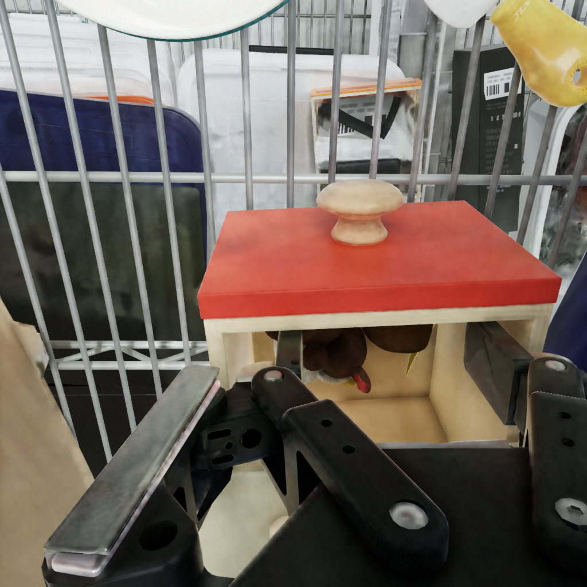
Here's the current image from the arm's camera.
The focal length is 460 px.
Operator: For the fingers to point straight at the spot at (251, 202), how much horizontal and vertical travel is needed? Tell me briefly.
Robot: Move the gripper 5.4 cm to the left and 3.8 cm up.
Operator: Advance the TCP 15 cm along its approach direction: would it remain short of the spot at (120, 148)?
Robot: Nope.
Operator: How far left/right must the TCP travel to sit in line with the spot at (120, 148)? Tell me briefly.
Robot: Around 11.4 cm to the left.
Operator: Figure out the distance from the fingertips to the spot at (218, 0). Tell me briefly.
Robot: approx 14.8 cm
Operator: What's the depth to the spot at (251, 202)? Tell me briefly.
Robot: Roughly 22.9 cm.
